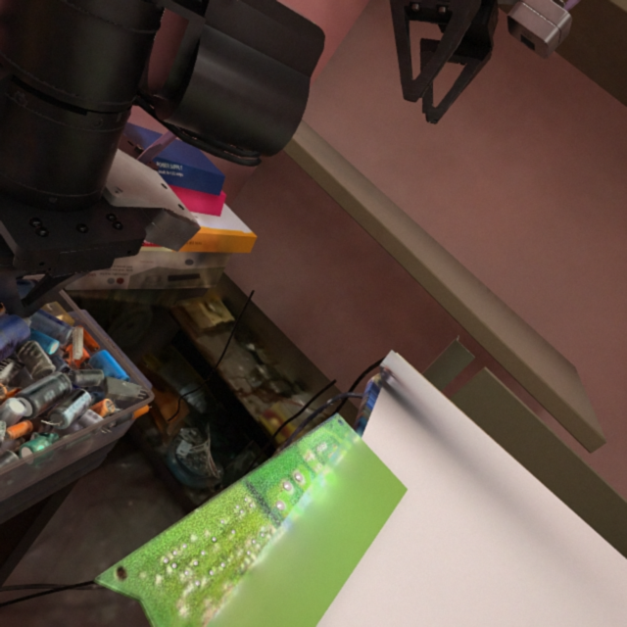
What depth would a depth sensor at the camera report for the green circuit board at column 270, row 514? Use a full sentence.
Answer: The distance from the camera to the green circuit board at column 270, row 514 is 0.213 m.
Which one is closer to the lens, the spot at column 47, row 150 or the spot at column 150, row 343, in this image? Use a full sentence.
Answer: In the depth comparison of the spot at column 47, row 150 and the spot at column 150, row 343, the closer one is the spot at column 47, row 150.
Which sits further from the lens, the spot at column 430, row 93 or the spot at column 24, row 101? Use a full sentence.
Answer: As for the spot at column 24, row 101 and the spot at column 430, row 93, the farther away is the spot at column 430, row 93.
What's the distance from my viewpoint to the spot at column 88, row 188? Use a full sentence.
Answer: The distance from the camera to the spot at column 88, row 188 is 0.228 m.
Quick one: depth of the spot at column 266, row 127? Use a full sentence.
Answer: From where the picture was taken, the spot at column 266, row 127 is about 0.230 m away.
